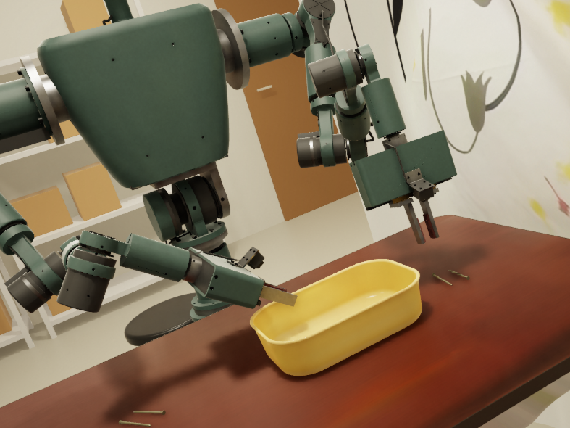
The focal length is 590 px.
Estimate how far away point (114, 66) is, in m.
1.064
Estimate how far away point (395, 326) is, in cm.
82.1
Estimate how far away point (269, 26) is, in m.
1.237
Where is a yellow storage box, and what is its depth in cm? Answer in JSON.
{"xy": [327, 305], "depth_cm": 93.8}
